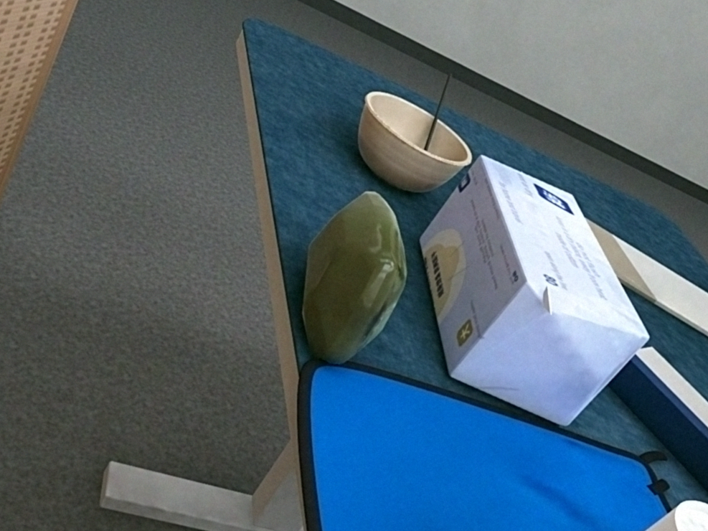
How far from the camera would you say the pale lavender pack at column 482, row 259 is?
65.4 centimeters
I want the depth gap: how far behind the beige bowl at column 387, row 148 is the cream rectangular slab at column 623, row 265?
19.6 centimeters
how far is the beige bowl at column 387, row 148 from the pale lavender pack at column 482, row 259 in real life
20.9 centimeters
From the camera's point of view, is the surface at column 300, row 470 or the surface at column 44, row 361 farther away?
the surface at column 44, row 361
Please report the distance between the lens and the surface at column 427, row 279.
74.4 centimeters
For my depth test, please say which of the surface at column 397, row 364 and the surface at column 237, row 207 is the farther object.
the surface at column 237, row 207
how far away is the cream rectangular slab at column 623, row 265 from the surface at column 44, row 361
98.6 centimeters
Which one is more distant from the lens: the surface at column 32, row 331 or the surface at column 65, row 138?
the surface at column 65, row 138
